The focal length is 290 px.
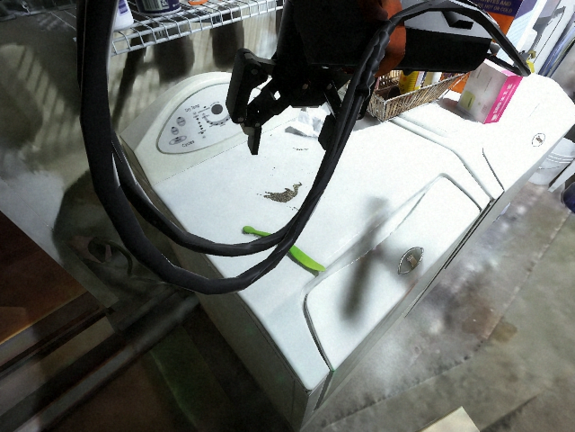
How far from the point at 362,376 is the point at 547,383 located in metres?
0.775

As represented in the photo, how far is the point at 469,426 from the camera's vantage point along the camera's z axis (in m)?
0.506

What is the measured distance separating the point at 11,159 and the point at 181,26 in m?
0.591

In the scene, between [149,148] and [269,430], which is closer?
[149,148]

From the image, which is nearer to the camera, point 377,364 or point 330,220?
point 330,220

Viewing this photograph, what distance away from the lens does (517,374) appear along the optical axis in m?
1.249

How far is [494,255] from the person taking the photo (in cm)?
165.3

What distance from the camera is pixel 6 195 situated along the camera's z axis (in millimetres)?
784

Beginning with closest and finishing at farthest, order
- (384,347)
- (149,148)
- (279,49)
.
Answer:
(279,49)
(149,148)
(384,347)

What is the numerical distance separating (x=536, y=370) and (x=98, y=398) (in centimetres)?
186.0

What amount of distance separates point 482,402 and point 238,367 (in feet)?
3.333

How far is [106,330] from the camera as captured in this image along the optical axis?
1210mm

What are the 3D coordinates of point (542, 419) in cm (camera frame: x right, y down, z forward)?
(100.0, 79.9, 114.3)

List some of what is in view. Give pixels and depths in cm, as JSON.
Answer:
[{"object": "wicker basket", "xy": [420, 101], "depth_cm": 89.4}, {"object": "white machine", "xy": [341, 299], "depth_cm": 55.0}, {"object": "white cloth", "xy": [307, 126], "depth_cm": 85.9}]

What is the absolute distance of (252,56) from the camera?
0.246 m

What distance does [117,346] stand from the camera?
1258 mm

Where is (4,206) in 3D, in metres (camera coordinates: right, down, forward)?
(-0.771, -0.026, 0.794)

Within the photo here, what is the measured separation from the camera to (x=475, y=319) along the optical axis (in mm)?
1410
